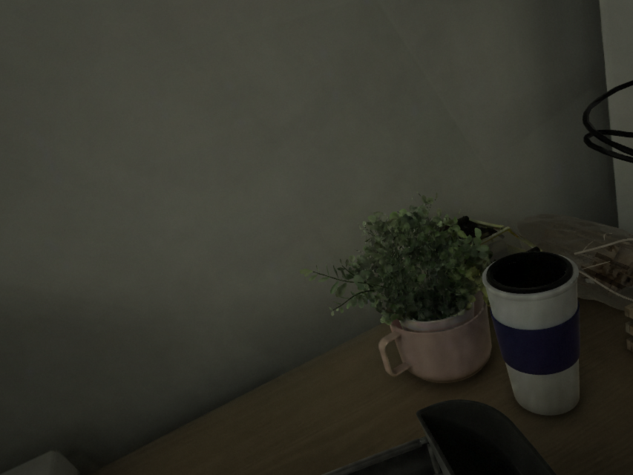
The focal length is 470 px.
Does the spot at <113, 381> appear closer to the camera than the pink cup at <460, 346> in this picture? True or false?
False
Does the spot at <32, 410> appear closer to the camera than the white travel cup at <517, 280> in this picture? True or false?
False
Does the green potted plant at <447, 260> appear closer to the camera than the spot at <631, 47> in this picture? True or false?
True
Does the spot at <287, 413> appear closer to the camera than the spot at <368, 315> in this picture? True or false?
True
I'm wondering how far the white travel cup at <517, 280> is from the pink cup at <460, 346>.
0.103 m
